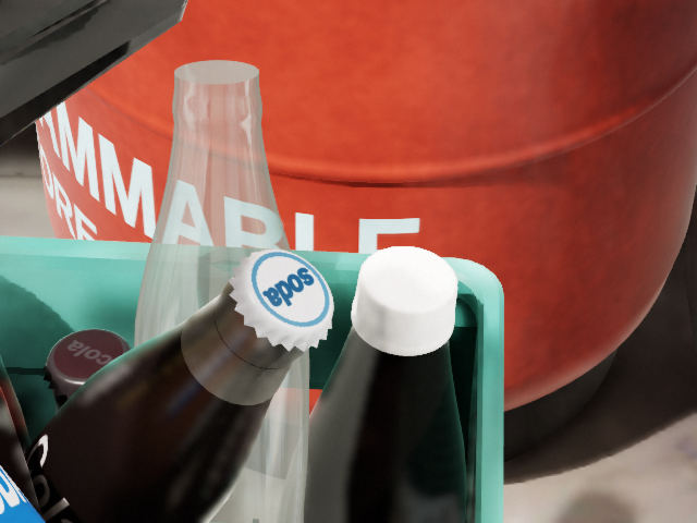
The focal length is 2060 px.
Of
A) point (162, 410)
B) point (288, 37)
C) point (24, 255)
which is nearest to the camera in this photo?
point (162, 410)

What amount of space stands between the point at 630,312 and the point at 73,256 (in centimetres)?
29.9

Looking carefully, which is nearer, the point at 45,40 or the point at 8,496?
the point at 45,40

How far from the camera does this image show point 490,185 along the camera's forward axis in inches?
30.03

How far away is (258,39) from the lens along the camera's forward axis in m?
0.714

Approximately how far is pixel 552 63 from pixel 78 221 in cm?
23.0

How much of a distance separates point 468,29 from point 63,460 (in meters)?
0.221

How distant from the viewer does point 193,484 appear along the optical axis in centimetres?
56.9

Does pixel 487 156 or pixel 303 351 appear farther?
pixel 487 156

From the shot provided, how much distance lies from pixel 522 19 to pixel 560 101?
0.048 metres

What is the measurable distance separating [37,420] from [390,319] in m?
0.165

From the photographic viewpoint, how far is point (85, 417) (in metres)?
0.576

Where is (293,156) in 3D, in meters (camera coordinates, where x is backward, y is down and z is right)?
(-0.748, -0.038, -0.020)

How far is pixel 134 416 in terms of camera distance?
0.562 meters

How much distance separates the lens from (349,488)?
653 millimetres

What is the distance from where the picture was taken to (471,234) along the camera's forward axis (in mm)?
779

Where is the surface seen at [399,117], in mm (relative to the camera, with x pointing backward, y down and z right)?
(-731, -51, 18)

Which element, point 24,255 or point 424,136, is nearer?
point 24,255

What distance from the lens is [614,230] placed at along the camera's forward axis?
2.690 ft

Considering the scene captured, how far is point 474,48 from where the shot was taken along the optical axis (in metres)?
0.713

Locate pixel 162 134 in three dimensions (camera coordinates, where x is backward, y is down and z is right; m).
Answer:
(-0.765, -0.047, -0.069)

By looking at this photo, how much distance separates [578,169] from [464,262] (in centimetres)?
13.3

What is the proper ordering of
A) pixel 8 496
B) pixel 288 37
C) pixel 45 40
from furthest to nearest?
1. pixel 288 37
2. pixel 8 496
3. pixel 45 40
